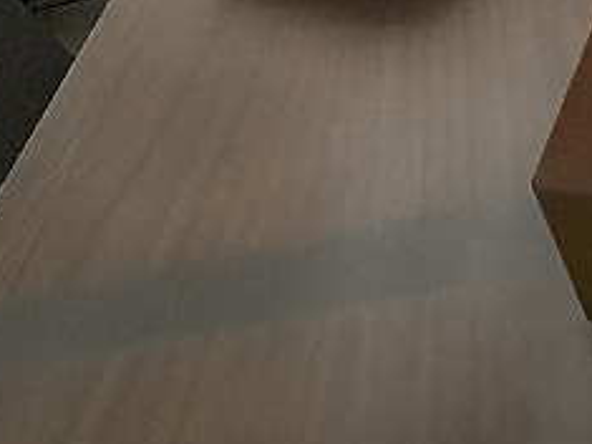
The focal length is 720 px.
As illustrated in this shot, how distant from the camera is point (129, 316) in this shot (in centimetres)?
17.8

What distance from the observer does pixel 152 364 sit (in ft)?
0.54

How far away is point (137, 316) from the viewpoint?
0.18 m

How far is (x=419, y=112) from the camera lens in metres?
0.17

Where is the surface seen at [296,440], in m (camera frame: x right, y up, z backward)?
(0.002, -0.038, -0.137)

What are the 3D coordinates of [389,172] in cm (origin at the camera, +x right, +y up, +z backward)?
(2.2, 1.1, -16.5)

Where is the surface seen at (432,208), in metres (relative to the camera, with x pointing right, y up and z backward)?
(0.030, 0.003, -0.152)

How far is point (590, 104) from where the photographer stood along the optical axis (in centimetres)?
9.6

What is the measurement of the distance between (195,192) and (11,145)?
0.40 metres

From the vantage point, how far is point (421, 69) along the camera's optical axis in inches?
7.13

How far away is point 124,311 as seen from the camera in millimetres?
180

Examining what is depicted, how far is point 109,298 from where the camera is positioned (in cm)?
18.5

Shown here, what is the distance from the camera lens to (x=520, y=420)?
11.6 cm
